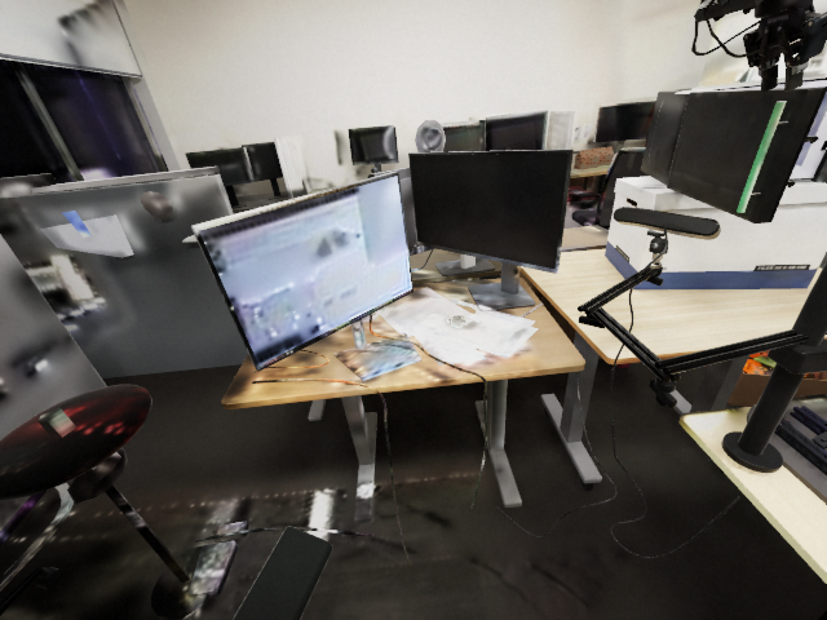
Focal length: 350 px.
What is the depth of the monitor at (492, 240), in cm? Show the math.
Physical size ~ 52.0 cm
Endpoints: (490, 151), (494, 309)
Size in pixels = sqrt((494 - 490)**2 + (309 - 151)**2) = 158 px
Depth = focal length * physical size / size in pixels = 350 * 52.0 / 158 = 115.2 cm
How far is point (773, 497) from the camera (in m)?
0.589
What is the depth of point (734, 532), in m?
1.213
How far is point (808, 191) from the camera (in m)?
0.942
